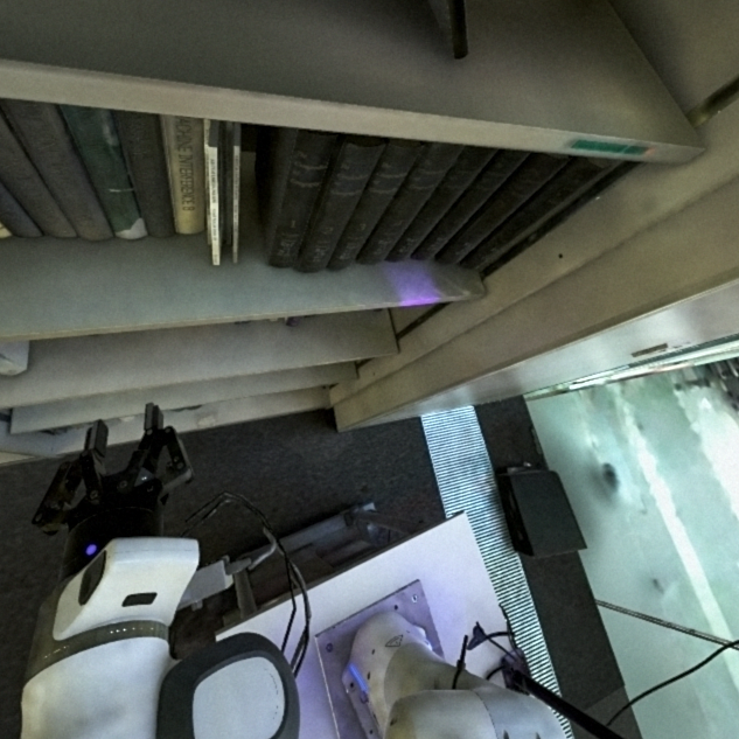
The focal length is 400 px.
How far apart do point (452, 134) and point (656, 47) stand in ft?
1.110

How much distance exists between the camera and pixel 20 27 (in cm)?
16.1

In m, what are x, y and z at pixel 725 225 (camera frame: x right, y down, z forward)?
(0.381, -0.168, 0.417)

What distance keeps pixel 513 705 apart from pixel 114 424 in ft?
4.500

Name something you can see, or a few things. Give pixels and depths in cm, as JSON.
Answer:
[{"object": "black case", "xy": [544, 525], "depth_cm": 193.4}]

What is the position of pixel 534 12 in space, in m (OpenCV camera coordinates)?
(0.170, -0.375, 0.339)

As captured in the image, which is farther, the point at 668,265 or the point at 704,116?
the point at 668,265

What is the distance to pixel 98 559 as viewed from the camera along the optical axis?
1.014 feet

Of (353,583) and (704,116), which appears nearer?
(704,116)

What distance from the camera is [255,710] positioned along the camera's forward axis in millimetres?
334

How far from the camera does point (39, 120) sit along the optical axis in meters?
0.310

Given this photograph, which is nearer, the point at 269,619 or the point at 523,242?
the point at 523,242

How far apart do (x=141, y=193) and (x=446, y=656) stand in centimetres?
107.7

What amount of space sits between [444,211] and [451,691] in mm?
664

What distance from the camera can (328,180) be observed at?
406 mm

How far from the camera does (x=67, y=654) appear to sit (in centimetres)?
30.1

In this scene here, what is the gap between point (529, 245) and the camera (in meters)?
0.616

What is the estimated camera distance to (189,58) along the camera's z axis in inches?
7.54
